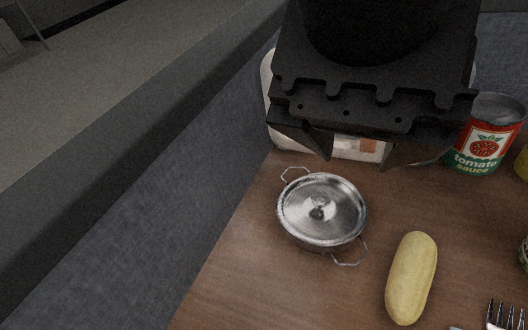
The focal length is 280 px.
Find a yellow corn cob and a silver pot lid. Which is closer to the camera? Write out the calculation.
Yellow corn cob: pixel (407, 280), depth: about 23.9 cm
Silver pot lid: pixel (326, 202), depth: about 28.5 cm
Comparison: 23.9 < 28.5
Closer to the camera: yellow corn cob
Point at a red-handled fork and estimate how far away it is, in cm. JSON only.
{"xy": [490, 311], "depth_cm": 23.5}
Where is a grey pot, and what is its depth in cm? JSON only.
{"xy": [306, 246], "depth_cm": 28.5}
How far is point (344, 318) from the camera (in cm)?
25.1
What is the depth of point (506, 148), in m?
0.315
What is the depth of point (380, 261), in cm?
28.2
